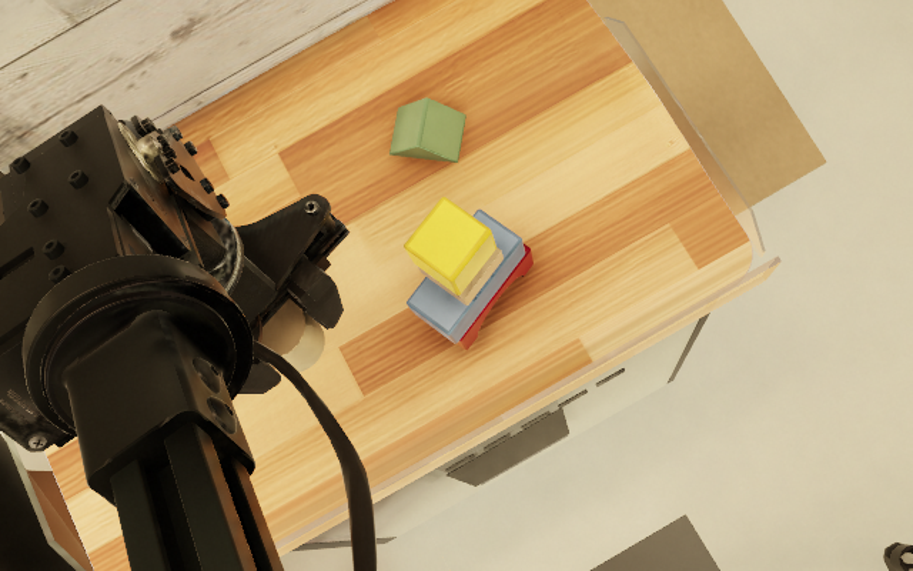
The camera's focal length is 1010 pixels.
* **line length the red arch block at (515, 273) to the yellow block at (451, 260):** 3.2 in
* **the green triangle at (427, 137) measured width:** 1.5 in
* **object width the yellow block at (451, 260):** 1.4 in
